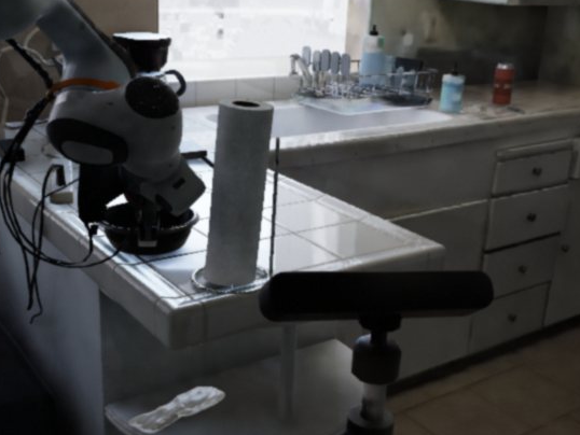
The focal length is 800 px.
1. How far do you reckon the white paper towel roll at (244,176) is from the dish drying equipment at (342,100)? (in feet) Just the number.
5.4
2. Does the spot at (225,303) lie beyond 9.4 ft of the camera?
No.
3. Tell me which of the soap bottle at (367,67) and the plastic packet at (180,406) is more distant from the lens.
soap bottle
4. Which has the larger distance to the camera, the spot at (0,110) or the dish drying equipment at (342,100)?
dish drying equipment at (342,100)
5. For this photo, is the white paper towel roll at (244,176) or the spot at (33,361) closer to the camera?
white paper towel roll at (244,176)
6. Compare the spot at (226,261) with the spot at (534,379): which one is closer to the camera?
spot at (226,261)
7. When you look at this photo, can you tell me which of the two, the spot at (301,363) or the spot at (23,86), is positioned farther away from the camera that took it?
spot at (23,86)
